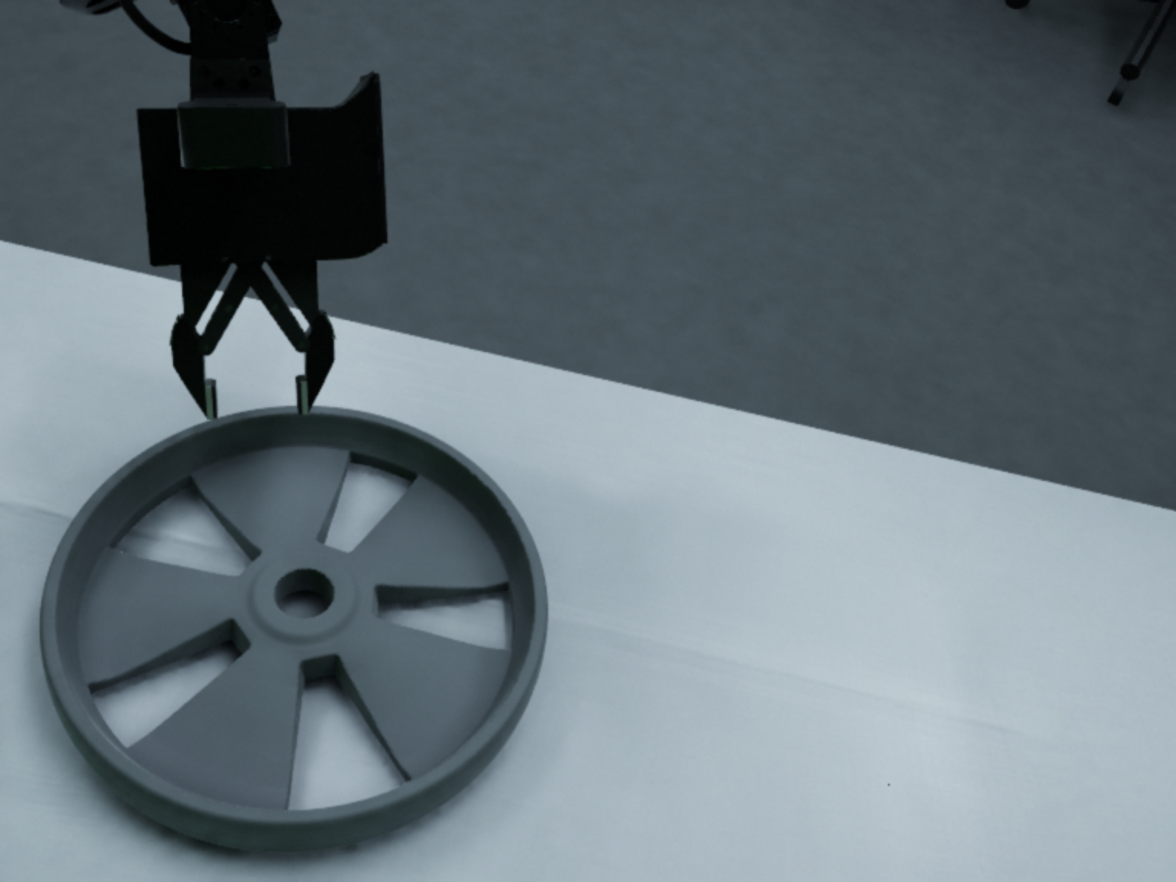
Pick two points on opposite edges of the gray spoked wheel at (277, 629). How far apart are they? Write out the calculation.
Physical span ~ 28.4 cm
Edge pixels: (39, 629), (547, 629)
Span in the image = 547 - 39 = 508 px
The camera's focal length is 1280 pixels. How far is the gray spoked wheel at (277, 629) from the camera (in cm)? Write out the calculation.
Distance from the camera = focal length * physical span / span in the image = 1280 * 28.4 / 508 = 71.6 cm
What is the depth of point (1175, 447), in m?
2.051
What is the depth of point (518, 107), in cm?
235.6
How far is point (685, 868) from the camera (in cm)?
72.0
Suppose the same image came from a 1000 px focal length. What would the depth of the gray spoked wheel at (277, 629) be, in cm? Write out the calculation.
Distance from the camera = focal length * physical span / span in the image = 1000 * 28.4 / 508 = 55.9 cm
